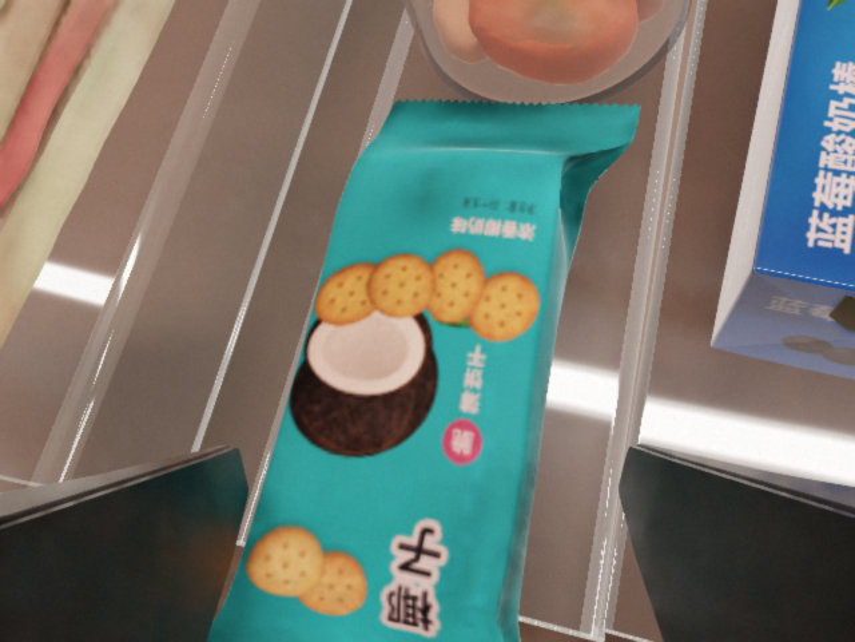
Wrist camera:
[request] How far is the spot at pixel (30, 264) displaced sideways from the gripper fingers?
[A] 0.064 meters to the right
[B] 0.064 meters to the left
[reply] B
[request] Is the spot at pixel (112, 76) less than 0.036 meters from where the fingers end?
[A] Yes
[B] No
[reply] B
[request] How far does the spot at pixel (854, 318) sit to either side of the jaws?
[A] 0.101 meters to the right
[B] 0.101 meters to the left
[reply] A
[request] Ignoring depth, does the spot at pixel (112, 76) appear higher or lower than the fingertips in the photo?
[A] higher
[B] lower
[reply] A
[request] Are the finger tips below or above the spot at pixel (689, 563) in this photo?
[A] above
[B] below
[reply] A
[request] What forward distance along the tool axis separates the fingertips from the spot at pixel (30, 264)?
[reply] 0.014 meters
